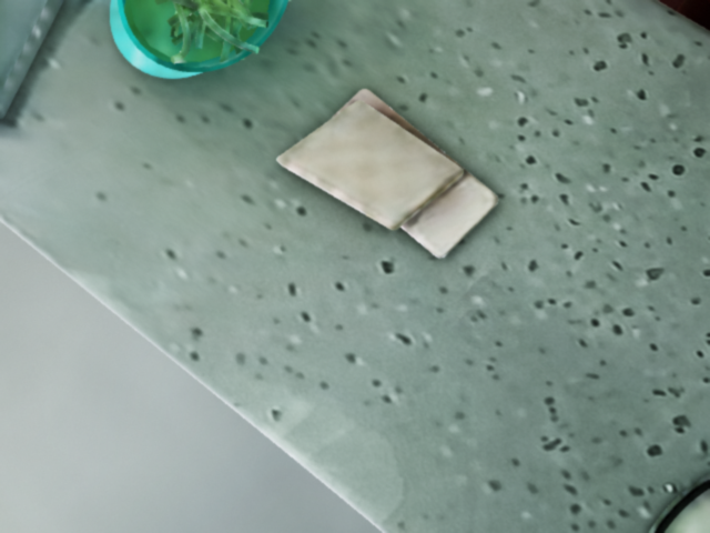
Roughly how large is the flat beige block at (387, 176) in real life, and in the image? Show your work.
Actual span: about 11.9 cm
Edges: (316, 129), (428, 204)
Span in the image = sqrt((428 - 316)^2 + (204 - 129)^2) = 135 px
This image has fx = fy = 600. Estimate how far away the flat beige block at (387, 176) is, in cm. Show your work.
Distance from the camera = focal length * actual span / span in the image = 600 * 11.9 / 135 = 52.9 cm
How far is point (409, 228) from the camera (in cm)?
52.6
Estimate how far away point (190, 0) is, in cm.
44.8
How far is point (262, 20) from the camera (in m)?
0.44
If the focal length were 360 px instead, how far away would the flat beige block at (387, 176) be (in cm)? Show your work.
Distance from the camera = focal length * actual span / span in the image = 360 * 11.9 / 135 = 31.7 cm
